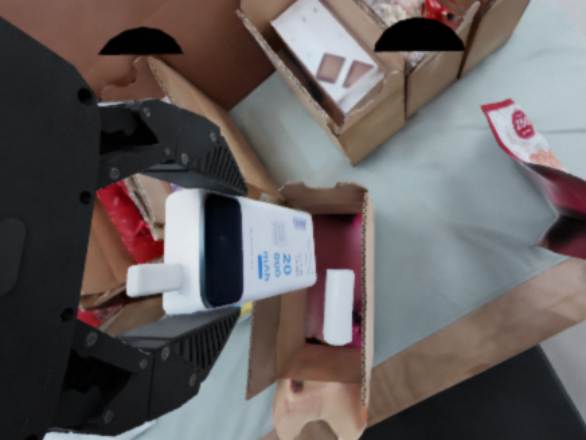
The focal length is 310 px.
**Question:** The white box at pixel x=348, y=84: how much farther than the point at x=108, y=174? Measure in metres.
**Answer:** 0.284 m

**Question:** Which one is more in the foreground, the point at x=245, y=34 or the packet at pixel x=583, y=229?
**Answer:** the packet at pixel x=583, y=229

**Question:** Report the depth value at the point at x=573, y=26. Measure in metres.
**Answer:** 0.421 m

